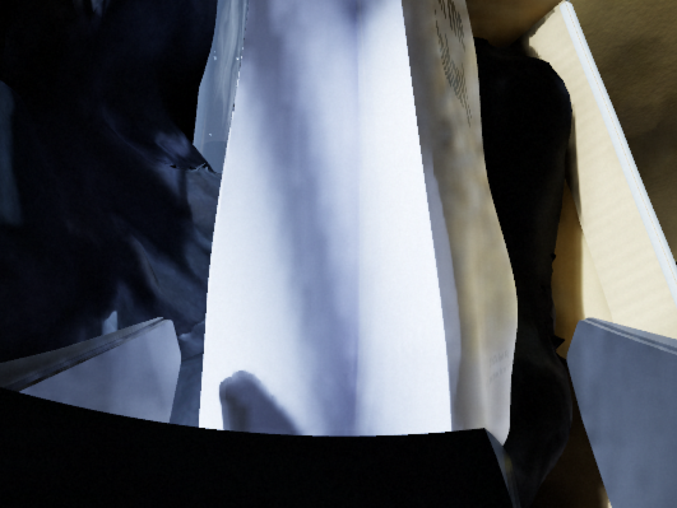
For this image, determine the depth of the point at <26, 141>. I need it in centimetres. 23.5
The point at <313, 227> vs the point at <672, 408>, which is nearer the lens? point at <672, 408>
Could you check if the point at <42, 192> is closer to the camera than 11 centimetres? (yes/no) No.
